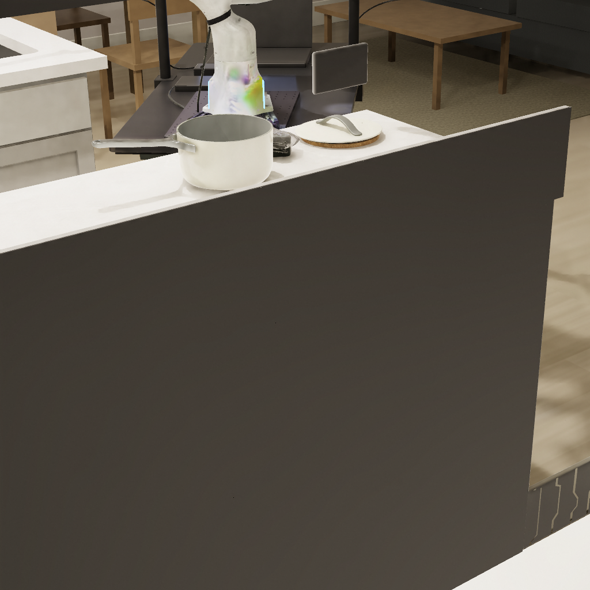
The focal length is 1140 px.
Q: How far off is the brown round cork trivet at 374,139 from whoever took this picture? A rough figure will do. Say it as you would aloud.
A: Two hundred sixty centimetres.
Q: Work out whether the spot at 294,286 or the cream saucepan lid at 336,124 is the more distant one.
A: The cream saucepan lid at 336,124.
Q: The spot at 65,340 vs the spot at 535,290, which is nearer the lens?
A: The spot at 65,340.
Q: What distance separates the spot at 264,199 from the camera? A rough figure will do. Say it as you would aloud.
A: One hundred ninety-one centimetres.
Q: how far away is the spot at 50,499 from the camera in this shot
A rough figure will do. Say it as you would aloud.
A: One hundred eighty-six centimetres.
